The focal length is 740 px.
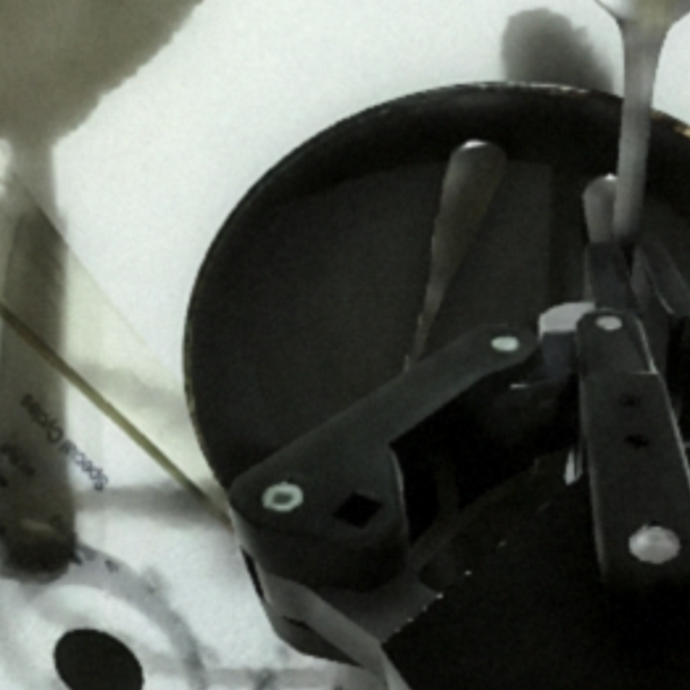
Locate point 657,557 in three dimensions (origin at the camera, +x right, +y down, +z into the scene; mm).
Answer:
(30, 22, 66)

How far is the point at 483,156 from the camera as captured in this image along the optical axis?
0.20 m

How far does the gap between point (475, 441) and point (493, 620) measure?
0.193 feet

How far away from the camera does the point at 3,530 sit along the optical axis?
22.7 cm

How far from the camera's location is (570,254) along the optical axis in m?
0.22

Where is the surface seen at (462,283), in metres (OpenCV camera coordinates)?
(0.038, -0.020, 0.233)

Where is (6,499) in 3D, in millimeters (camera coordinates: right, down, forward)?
(-115, 54, 230)

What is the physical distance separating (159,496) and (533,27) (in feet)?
0.67

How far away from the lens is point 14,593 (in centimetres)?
22.5

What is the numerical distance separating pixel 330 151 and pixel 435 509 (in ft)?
0.38

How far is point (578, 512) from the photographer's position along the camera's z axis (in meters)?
0.09

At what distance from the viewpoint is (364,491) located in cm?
8.9

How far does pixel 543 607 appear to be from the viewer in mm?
73

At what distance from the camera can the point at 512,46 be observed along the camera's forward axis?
0.19 metres

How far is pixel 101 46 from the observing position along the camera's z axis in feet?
0.72

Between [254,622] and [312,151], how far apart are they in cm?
18.4
